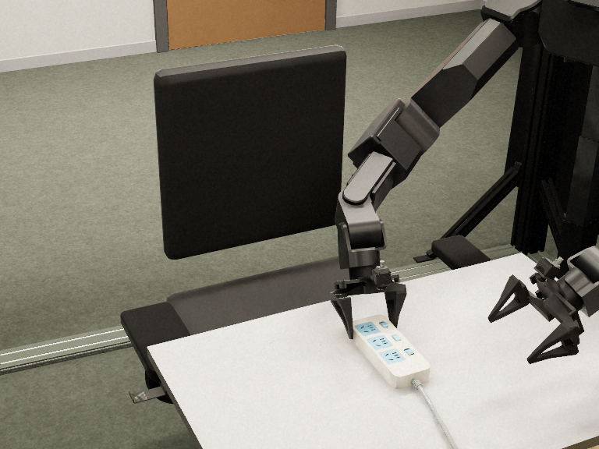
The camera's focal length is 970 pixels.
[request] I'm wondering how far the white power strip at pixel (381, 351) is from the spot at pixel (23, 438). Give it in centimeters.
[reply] 117cm
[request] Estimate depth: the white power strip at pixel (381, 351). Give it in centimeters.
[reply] 161cm
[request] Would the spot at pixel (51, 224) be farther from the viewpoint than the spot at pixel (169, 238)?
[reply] Yes
